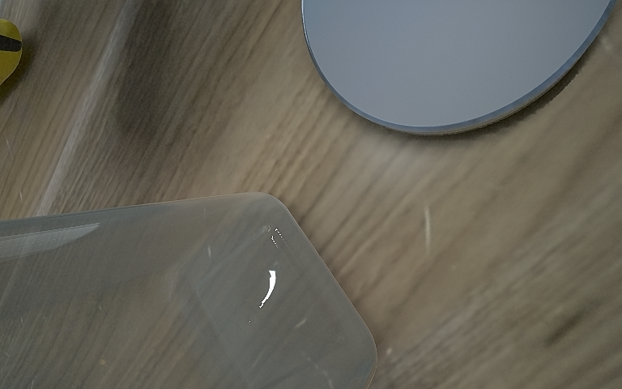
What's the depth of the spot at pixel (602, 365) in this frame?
It's about 0.096 m away.
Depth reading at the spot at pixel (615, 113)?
I'd estimate 0.091 m.
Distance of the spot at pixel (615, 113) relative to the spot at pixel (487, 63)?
The distance is about 0.036 m.
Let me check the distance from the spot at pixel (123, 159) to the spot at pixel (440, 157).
0.156 m or so.
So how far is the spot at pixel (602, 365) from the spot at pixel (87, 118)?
0.244 m
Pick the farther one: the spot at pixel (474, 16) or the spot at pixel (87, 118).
My answer is the spot at pixel (87, 118).
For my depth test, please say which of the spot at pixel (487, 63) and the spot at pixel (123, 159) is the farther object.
That's the spot at pixel (123, 159).
